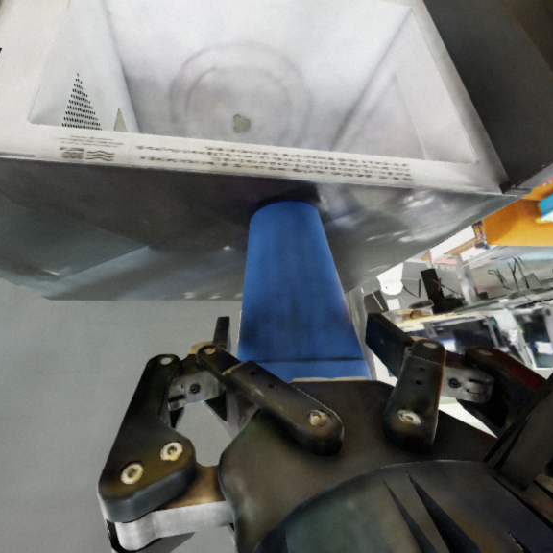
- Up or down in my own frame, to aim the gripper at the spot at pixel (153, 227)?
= up
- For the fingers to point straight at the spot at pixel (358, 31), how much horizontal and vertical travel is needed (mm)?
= right: 90, then up: 259
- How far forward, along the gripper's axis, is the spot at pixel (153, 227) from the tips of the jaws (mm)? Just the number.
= 52
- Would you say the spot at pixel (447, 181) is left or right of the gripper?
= right
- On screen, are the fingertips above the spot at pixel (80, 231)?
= no
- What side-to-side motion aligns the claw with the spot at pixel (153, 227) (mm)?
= left: 109
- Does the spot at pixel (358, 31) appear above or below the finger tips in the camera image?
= above
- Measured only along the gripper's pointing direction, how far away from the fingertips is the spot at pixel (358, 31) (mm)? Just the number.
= 180
